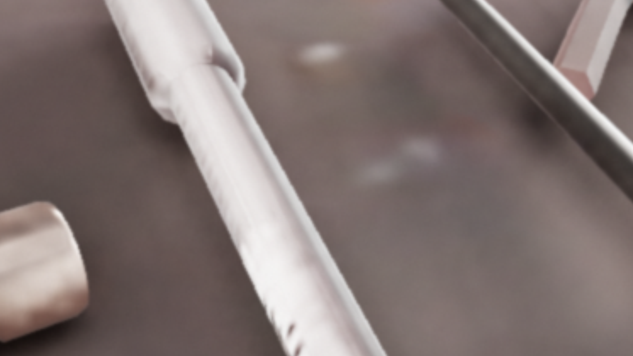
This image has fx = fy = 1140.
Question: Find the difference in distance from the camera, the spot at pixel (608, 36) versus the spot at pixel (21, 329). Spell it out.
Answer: five centimetres

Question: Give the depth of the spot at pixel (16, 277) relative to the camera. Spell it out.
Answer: eleven centimetres

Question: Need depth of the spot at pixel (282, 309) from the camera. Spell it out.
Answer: eleven centimetres

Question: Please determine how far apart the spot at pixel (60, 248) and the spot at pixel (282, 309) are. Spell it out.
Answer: two centimetres

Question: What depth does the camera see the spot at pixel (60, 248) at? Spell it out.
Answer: eleven centimetres

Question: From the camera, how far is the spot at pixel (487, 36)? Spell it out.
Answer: fifteen centimetres

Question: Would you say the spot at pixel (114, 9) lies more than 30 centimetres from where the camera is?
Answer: no

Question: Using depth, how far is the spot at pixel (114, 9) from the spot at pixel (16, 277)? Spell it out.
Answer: six centimetres

